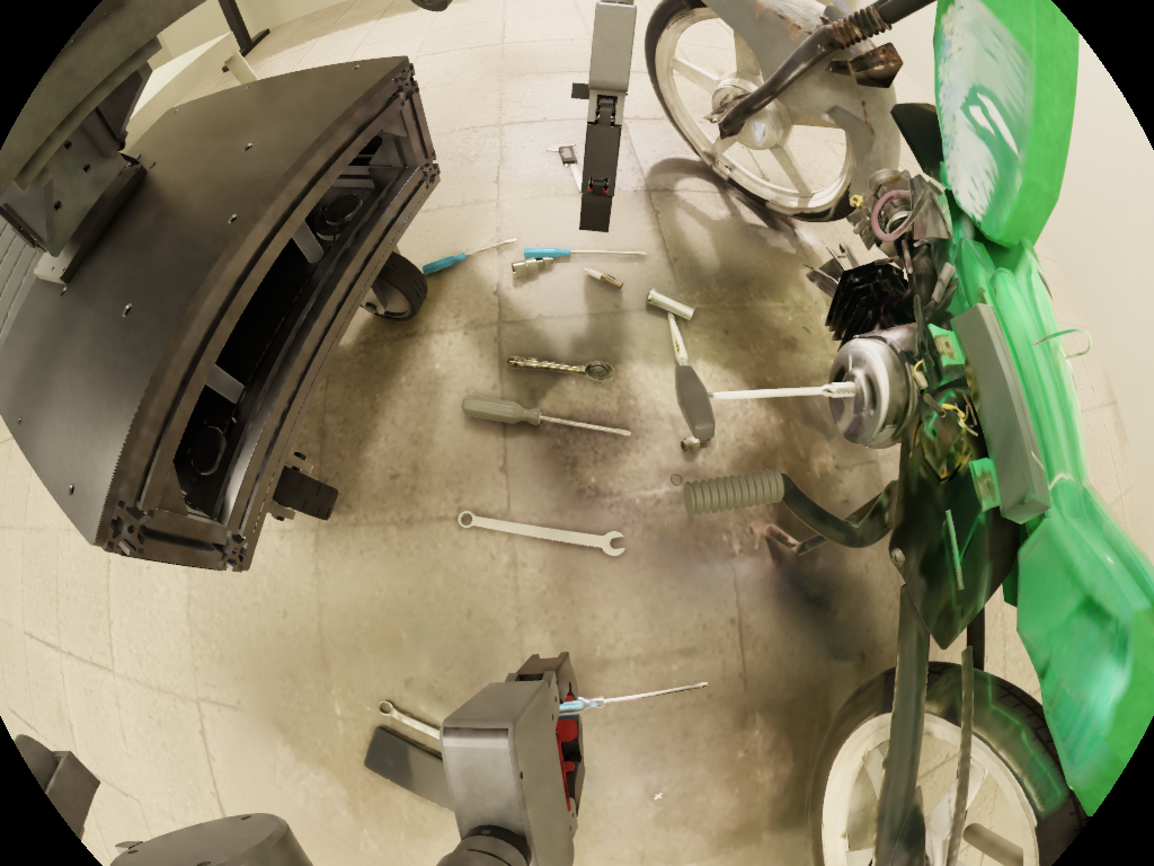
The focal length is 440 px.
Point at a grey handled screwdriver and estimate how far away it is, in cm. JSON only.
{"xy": [506, 413], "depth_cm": 59.7}
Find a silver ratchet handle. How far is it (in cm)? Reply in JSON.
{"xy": [600, 373], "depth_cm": 62.4}
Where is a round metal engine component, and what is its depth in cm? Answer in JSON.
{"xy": [867, 356], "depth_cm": 33.7}
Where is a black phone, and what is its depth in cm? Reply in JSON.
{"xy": [428, 772], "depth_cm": 44.8}
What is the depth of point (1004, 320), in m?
0.212
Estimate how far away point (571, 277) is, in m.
0.706
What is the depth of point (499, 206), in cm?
76.3
